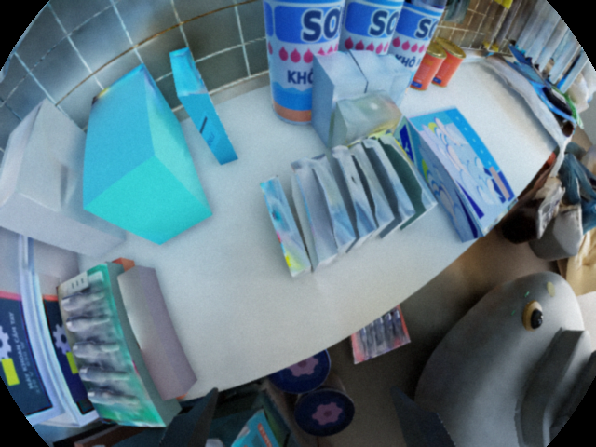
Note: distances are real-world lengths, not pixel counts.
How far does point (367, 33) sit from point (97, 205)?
0.824ft

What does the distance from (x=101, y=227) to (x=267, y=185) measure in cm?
16.9

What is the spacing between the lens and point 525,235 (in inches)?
17.94

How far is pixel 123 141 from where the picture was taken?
0.116m

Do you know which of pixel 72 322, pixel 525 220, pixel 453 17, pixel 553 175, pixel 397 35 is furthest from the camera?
pixel 525 220

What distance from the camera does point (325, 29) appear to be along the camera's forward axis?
5.19 inches

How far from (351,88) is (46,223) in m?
0.278

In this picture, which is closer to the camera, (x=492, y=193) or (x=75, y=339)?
(x=75, y=339)

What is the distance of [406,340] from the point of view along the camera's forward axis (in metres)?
0.449

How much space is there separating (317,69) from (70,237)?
26.9 cm

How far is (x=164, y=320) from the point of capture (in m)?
0.163

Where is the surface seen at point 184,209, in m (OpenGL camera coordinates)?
(-0.093, 0.012, -0.173)

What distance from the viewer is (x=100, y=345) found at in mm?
120

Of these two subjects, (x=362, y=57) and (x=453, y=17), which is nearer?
(x=362, y=57)

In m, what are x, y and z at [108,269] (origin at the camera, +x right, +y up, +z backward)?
(-0.158, -0.038, -0.144)

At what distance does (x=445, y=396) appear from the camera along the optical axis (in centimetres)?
28.1

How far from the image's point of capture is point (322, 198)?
153mm
